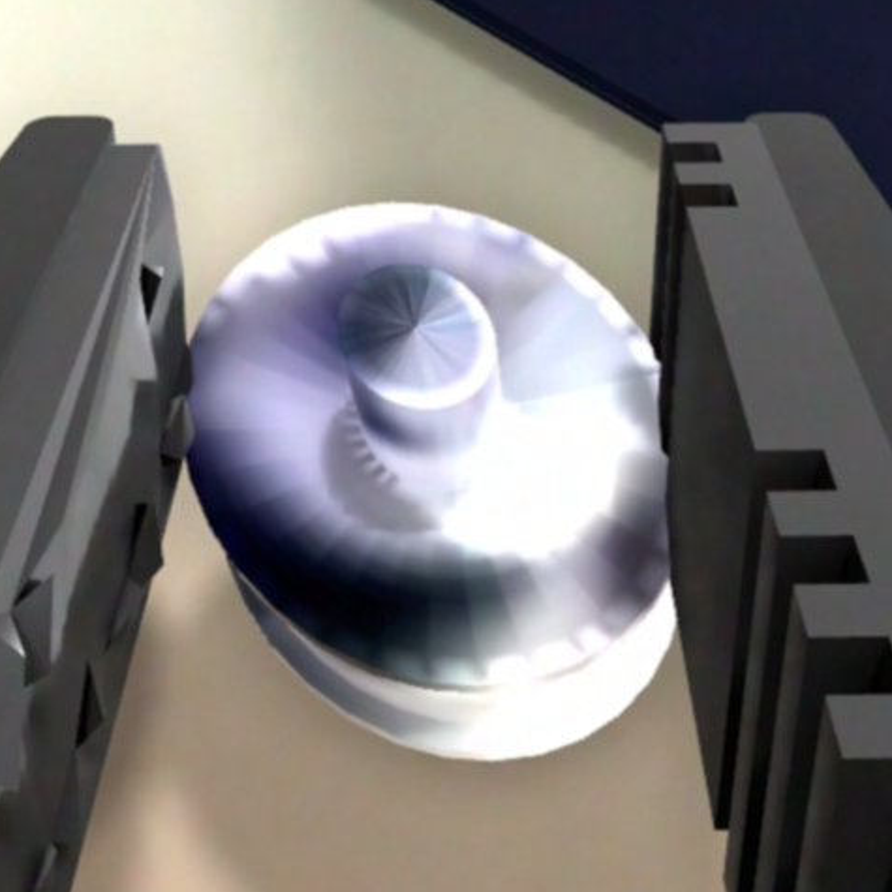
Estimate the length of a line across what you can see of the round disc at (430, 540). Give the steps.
True size ≈ 2.5 cm
Edge pixels: (414, 204), (441, 756)
Size in the image = √((441 - 414)² + (756 - 204)²) = 553 px
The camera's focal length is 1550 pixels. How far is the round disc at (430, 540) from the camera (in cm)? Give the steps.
Distance = focal length · true size / size in the image = 1550 · 2.5 / 553 = 7.0 cm
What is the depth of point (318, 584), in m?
0.064
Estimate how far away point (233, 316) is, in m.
0.071
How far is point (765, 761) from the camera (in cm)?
4.6
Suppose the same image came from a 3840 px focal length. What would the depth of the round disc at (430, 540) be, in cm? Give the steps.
Distance = focal length · true size / size in the image = 3840 · 2.5 / 553 = 17.4 cm
